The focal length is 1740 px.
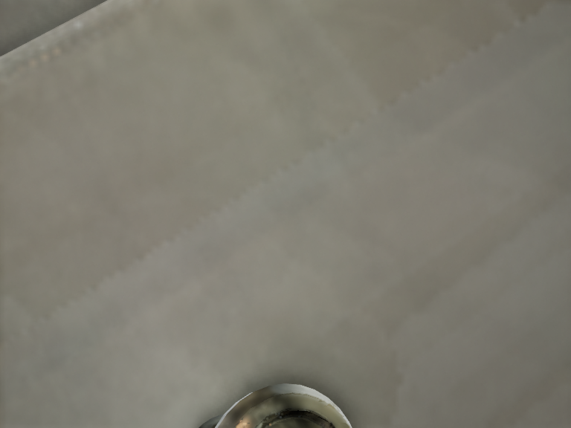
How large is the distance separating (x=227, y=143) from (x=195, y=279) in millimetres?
25

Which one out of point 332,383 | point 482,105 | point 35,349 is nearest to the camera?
point 35,349

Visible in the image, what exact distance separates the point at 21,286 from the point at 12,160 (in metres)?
0.02

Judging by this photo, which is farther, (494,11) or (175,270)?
(494,11)

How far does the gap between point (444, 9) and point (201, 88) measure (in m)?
0.06

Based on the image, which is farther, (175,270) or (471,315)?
(471,315)

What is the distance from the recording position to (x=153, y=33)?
296mm

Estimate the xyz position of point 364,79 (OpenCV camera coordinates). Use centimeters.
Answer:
(1.4, -2.5, 31.8)

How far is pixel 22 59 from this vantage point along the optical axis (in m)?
0.28

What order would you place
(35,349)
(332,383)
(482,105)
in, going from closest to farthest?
(35,349), (332,383), (482,105)

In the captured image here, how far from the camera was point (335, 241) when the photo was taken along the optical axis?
313 millimetres

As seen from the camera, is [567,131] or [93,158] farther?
[567,131]

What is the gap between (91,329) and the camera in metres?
0.29

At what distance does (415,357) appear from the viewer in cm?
32.2

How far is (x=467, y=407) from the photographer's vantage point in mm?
327

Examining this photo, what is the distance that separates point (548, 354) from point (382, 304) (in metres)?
0.04

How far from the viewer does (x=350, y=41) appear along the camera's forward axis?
31.7 centimetres

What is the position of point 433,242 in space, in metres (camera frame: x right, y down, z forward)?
(0.028, 0.005, 0.325)

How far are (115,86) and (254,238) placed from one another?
3.7 centimetres

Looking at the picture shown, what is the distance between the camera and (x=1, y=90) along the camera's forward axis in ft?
0.92

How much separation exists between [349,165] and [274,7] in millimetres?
32

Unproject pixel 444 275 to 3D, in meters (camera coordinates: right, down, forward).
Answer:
(0.030, 0.011, 0.326)

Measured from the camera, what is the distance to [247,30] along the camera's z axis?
0.31 m
